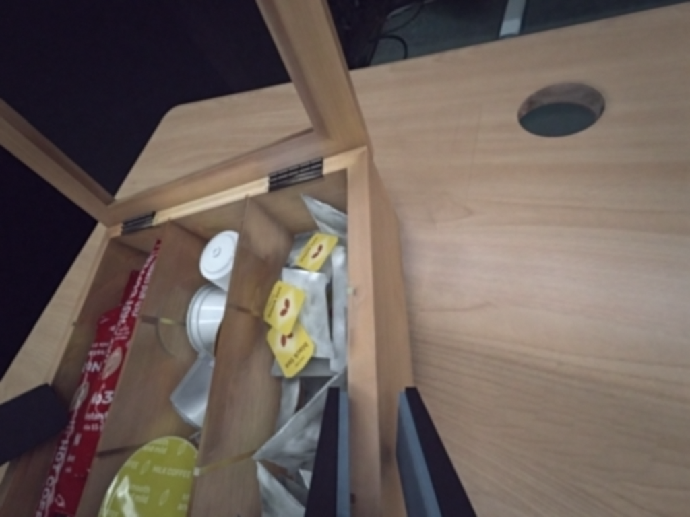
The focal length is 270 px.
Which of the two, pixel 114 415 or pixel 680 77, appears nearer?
pixel 114 415

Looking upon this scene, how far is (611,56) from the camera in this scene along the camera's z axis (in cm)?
19.4

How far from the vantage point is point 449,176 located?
208 mm

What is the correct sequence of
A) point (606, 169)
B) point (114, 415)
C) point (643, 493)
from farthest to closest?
point (606, 169)
point (114, 415)
point (643, 493)

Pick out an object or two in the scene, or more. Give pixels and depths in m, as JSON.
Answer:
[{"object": "yellow tag", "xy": [321, 243], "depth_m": 0.165}]

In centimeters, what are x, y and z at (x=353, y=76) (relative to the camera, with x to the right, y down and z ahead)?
(0.9, -20.4, 30.3)

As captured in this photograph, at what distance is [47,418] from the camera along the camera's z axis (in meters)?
0.164

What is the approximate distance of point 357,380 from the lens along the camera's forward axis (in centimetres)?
10.1

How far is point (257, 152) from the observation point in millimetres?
158

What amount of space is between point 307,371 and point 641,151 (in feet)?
0.779

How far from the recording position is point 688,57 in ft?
0.570

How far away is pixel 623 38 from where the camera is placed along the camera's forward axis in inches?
7.71

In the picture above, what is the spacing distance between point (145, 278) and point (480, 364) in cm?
22.1

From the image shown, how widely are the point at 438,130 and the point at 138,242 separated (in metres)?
0.268

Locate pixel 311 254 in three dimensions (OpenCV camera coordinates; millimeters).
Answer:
(-20, -2, 166)

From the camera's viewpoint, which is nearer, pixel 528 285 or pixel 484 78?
pixel 528 285

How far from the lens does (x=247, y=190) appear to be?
171mm
